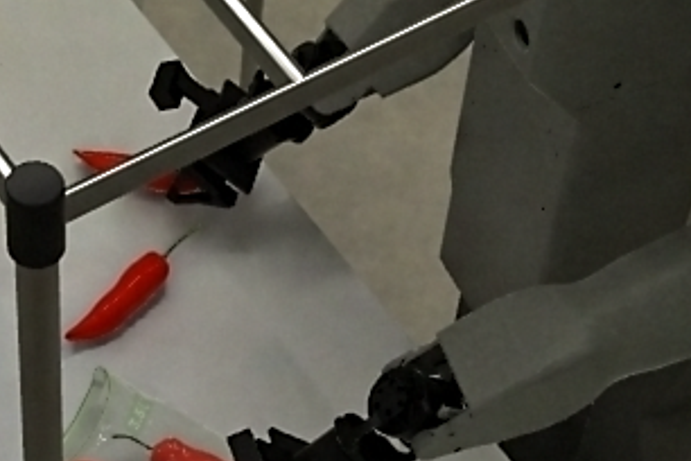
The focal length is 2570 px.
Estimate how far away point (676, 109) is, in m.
2.22
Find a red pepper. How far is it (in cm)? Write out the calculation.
Location: (143, 276)
Endpoints: (81, 340), (198, 223)
Apparent size = sqrt((198 - 81)^2 + (340 - 223)^2) = 165 px
True size ≈ 16.8 cm
Distance = focal length * true size / apparent size = 2570 * 16.8 / 165 = 261.7 cm
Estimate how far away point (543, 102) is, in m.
2.24
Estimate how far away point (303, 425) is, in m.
2.48
